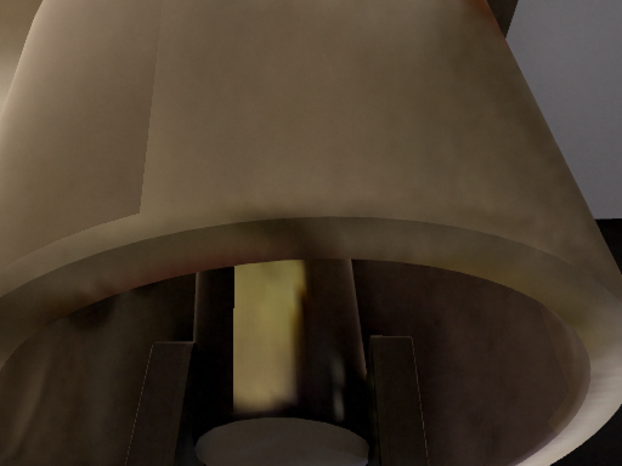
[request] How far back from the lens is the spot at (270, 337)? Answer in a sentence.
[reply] Looking through the camera, the spot at (270, 337) is about 104 mm away.
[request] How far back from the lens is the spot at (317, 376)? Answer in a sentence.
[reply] Looking through the camera, the spot at (317, 376) is about 103 mm away.
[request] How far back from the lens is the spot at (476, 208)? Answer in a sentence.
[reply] Looking through the camera, the spot at (476, 208) is about 59 mm away.
